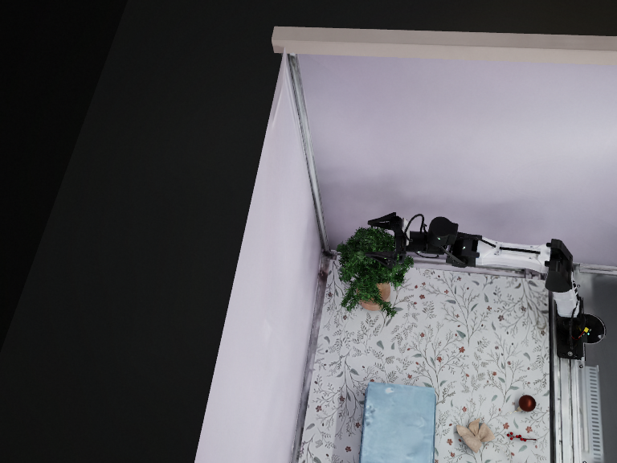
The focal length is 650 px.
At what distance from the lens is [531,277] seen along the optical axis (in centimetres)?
211.3

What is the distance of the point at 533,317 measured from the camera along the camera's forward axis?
79.92 inches

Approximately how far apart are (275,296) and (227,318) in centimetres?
40.2

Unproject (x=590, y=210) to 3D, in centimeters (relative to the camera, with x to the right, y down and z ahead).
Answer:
(77.9, -5.9, 181.0)

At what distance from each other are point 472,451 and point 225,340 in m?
1.055

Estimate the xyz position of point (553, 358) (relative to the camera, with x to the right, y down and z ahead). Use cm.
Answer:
(73.7, 38.1, 197.1)

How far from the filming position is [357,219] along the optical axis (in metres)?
2.086

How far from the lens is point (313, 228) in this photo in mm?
2011

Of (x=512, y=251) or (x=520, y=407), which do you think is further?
(x=520, y=407)

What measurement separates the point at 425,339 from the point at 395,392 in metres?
0.228

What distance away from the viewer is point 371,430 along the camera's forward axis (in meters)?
1.838

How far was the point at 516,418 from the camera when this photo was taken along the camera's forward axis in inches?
74.58

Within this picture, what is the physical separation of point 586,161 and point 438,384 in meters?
0.781

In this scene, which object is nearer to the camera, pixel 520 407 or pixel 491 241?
pixel 491 241

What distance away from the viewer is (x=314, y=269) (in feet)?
6.911

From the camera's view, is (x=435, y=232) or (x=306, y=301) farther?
(x=306, y=301)

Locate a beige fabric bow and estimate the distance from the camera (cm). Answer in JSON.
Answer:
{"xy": [486, 433], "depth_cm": 186.3}

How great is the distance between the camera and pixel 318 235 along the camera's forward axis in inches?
83.80
